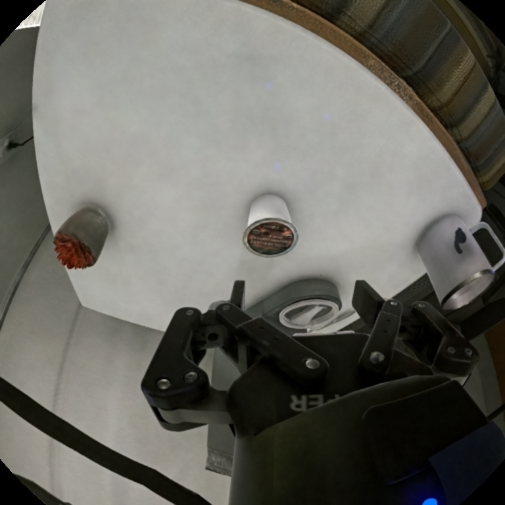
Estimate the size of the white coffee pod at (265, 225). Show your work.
Real size: about 5.8 cm
Endpoints: (254, 201), (279, 256)
Size in pixels = sqrt((279 - 254)^2 + (256 - 201)^2) = 60 px
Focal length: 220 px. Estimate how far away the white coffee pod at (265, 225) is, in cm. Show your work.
Distance from the camera = focal length * real size / size in pixels = 220 * 5.8 / 60 = 21.3 cm
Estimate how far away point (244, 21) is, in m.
0.097
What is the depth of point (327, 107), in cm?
14.7
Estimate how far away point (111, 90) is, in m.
0.127
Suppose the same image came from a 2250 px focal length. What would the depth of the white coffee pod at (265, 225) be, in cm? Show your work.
Distance from the camera = focal length * real size / size in pixels = 2250 * 5.8 / 60 = 217.5 cm
